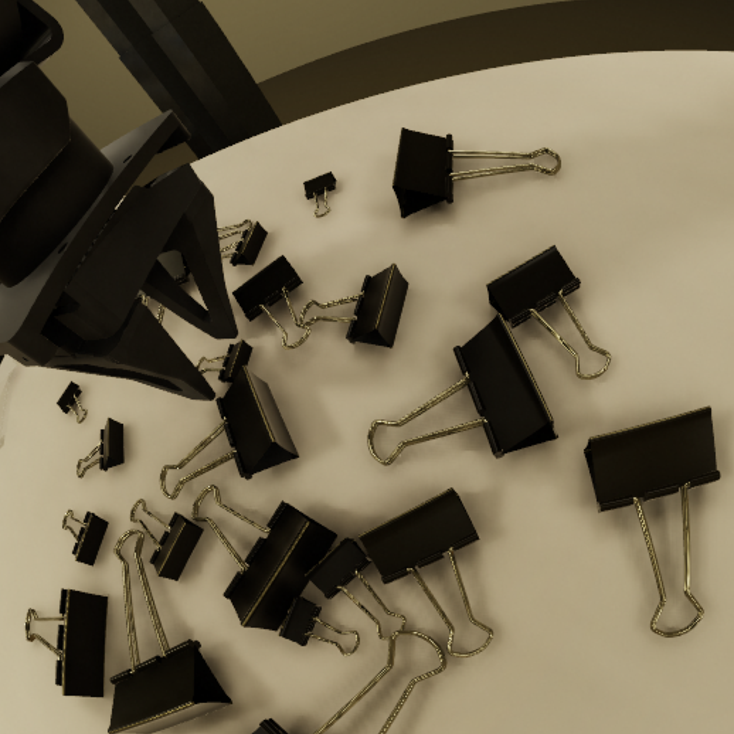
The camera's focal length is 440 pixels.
**What's the distance to the extra large black clip near x=434, y=155 from the camera position?
a: 21.2cm
b: 10.8cm
c: 5.5cm**
a: 21.2cm

**Tell me: the point at x=221, y=407 or the point at x=167, y=337, which is nearer the camera?
a: the point at x=167, y=337
b: the point at x=221, y=407**
a: the point at x=167, y=337

**Depth reading at the point at x=21, y=84?
a: 7.5cm
b: 10.6cm**
a: 7.5cm

